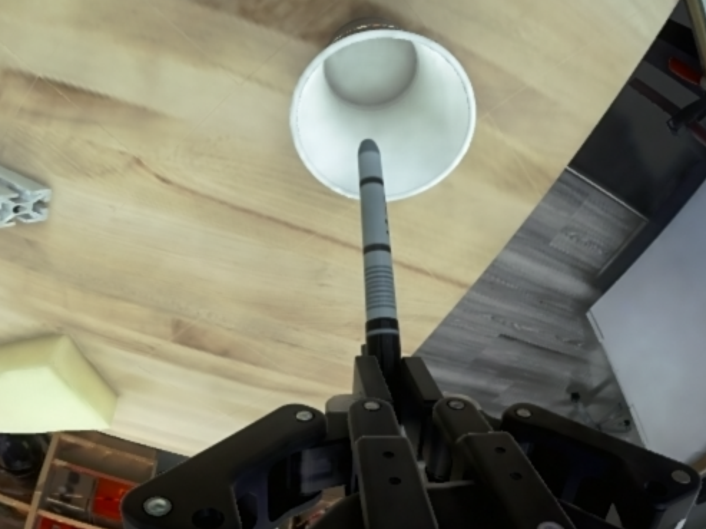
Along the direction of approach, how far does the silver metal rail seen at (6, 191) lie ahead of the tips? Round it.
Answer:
In the gripper's forward direction, the gap from the tips to the silver metal rail seen at (6, 191) measures 7 in.
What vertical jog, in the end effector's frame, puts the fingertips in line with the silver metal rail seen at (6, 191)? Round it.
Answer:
The gripper's vertical error to the silver metal rail seen at (6, 191), expressed in its own frame, is 3 in up.
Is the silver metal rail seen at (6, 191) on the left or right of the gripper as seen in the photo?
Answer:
Aligning the TCP with the silver metal rail seen at (6, 191) requires a shift to the left.
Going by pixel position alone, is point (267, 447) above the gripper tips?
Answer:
No.
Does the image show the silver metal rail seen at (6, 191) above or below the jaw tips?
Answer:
In the image, the silver metal rail seen at (6, 191) is above the jaw tips.
